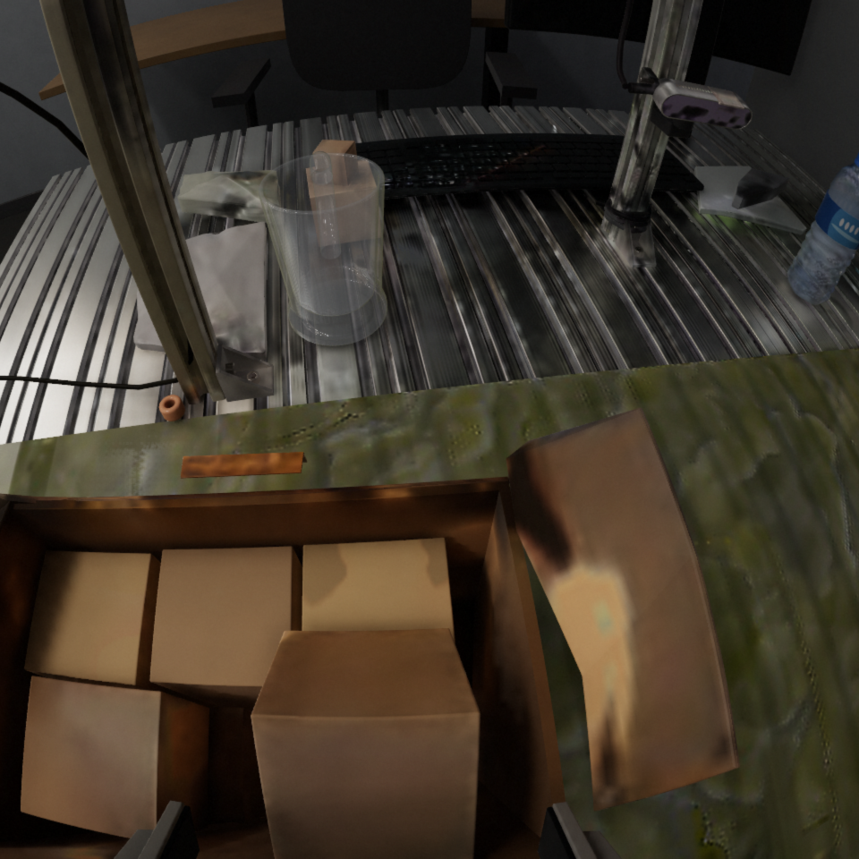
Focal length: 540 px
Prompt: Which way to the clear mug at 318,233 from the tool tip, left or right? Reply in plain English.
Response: Compared with the jaws, the clear mug at 318,233 is off to the left.

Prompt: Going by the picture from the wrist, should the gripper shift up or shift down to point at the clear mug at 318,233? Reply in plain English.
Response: Judging by the wrist camera, the tool tip reaches alignment with the clear mug at 318,233 by moving up.

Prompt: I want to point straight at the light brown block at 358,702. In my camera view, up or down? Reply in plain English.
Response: In image space, the end effector points at the light brown block at 358,702 after moving up.

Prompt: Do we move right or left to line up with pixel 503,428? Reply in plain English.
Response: To bring the tool in line with pixel 503,428, nudge it right.

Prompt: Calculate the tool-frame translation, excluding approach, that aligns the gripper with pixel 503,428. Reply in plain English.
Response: The sideways and vertical offset from the gripper's axis to pixel 503,428 is 9.2 centimeters right and 9.3 centimeters up.

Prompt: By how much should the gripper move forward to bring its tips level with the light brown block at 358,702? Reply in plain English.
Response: For the fingertips to be even with the light brown block at 358,702, the arm must advance 0.9 centimeters.

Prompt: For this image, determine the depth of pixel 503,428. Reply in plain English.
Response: The camera sees pixel 503,428 at a depth of 36.5 centimeters.

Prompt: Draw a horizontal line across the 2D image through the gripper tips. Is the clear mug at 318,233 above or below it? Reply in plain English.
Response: The clear mug at 318,233 appears above the gripper tips in the 2D image.

